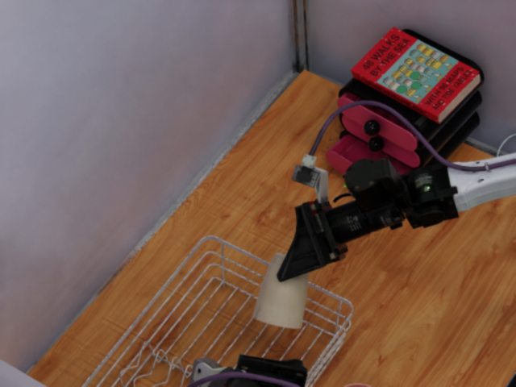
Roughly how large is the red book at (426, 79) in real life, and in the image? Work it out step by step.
Real size: about 20.0 cm
Endpoints: (371, 49), (463, 99)
Size in the image = sqrt((463 - 371)^2 + (99 - 49)^2) = 105 px
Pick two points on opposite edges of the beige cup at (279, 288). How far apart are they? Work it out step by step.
Real size: about 7.1 cm
Endpoints: (262, 284), (306, 296)
Size in the image = sqrt((306 - 262)^2 + (296 - 284)^2) = 46 px
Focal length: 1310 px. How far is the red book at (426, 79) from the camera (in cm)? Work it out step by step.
Depth = focal length * real size / size in the image = 1310 * 20.0 / 105 = 249.5 cm
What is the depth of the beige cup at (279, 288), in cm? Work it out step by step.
Depth = focal length * real size / size in the image = 1310 * 7.1 / 46 = 202.2 cm
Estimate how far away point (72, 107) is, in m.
2.10
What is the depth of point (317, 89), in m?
2.67
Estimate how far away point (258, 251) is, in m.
2.42
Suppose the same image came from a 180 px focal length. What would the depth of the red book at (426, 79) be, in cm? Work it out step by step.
Depth = focal length * real size / size in the image = 180 * 20.0 / 105 = 34.3 cm
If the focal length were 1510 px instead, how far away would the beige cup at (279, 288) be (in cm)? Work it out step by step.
Depth = focal length * real size / size in the image = 1510 * 7.1 / 46 = 233.1 cm
